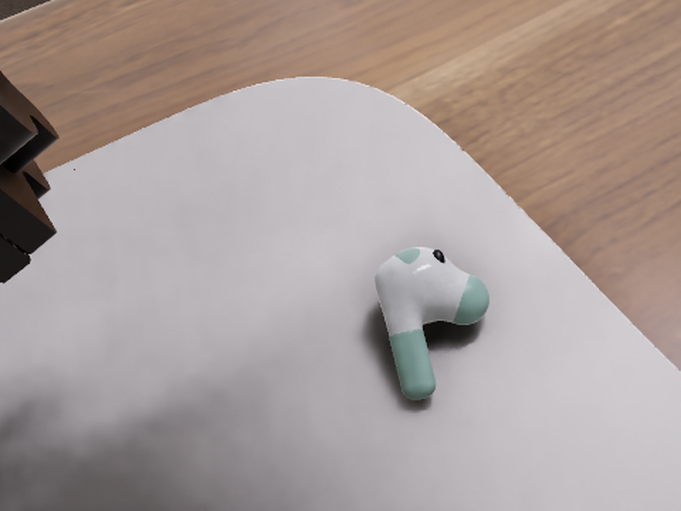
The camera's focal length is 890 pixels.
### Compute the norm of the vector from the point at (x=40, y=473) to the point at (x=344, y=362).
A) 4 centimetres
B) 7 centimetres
B) 7 centimetres

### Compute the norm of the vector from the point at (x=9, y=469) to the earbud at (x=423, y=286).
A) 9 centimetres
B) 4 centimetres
A) 9 centimetres

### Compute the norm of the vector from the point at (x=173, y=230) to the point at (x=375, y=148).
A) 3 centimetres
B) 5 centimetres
B) 5 centimetres

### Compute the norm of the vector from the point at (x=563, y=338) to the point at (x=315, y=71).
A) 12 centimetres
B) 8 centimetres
A) 12 centimetres

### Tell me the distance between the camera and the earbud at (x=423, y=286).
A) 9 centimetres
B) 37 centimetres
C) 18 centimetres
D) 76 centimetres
C) 18 centimetres

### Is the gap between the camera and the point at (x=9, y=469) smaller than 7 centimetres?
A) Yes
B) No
B) No

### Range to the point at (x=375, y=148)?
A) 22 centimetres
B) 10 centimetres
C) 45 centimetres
A) 22 centimetres

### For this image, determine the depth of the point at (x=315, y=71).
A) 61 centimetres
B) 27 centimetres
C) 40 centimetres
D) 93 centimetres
B) 27 centimetres

